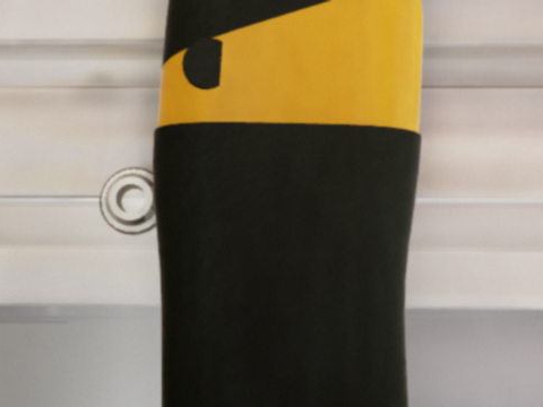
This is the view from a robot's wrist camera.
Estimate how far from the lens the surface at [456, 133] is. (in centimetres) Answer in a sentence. The range from the camera to the surface at [456, 133] is 12.0 centimetres.
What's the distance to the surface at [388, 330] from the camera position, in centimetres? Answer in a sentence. Relative to the camera, the surface at [388, 330] sits at a depth of 9.0 centimetres.
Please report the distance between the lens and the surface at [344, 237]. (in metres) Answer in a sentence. The surface at [344, 237] appears at a camera distance of 0.091 metres.
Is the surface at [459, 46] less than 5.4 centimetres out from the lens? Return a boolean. False
